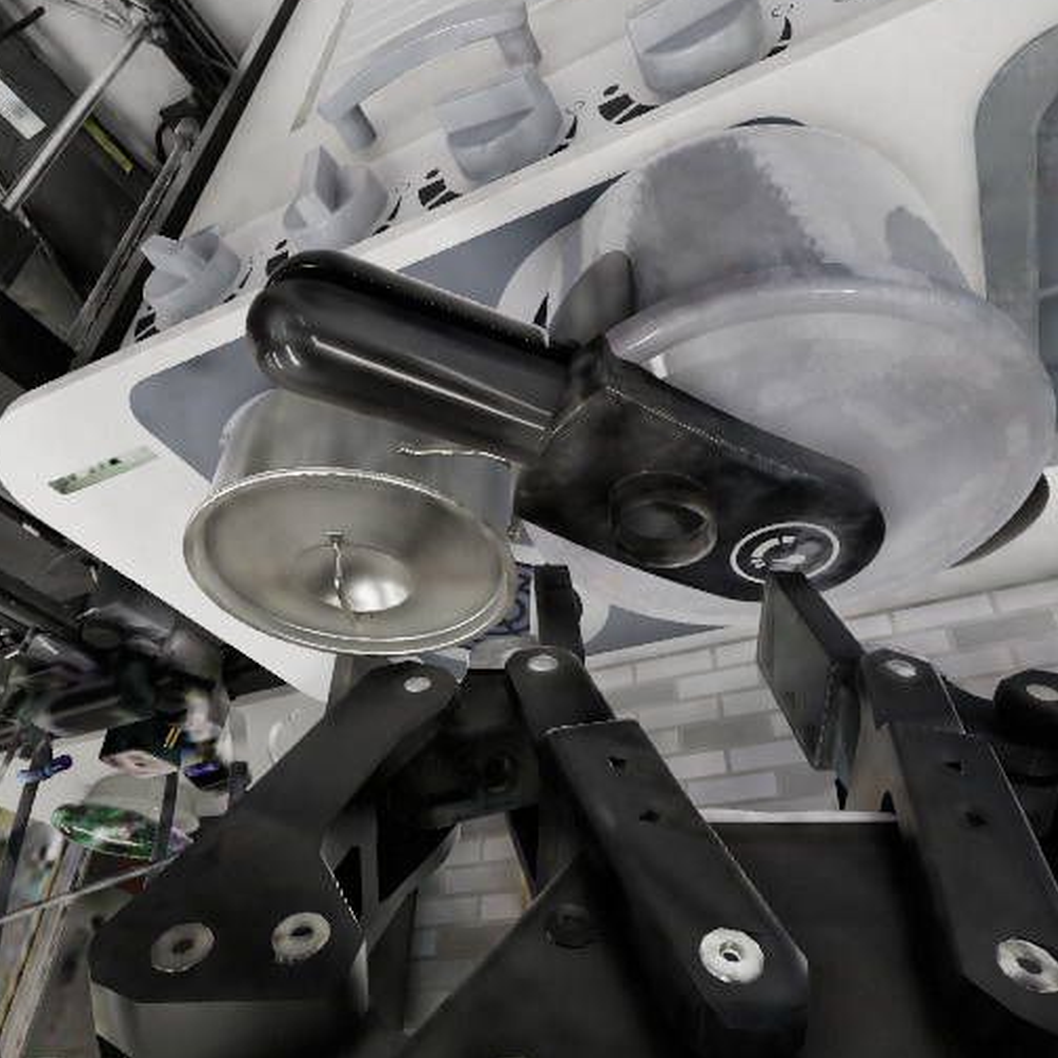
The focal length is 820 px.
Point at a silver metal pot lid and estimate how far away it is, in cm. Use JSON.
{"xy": [451, 585], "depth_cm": 30.8}
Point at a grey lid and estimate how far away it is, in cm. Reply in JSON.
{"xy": [739, 385], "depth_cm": 17.5}
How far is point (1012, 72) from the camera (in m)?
0.210
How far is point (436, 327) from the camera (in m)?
0.173
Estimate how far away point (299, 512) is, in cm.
27.5
